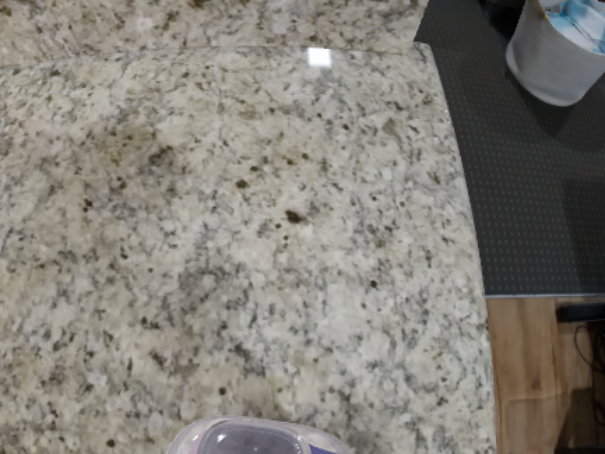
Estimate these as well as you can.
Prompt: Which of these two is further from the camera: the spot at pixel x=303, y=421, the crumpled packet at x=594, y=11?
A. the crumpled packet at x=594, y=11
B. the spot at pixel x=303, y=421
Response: A

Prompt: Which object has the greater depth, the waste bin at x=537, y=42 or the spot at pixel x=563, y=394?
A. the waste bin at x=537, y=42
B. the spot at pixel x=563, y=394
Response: A

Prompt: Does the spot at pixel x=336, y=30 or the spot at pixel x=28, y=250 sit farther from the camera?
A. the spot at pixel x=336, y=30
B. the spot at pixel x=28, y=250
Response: A

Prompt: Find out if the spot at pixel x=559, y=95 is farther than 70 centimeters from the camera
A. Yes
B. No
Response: A

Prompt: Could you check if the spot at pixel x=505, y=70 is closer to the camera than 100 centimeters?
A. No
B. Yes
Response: A

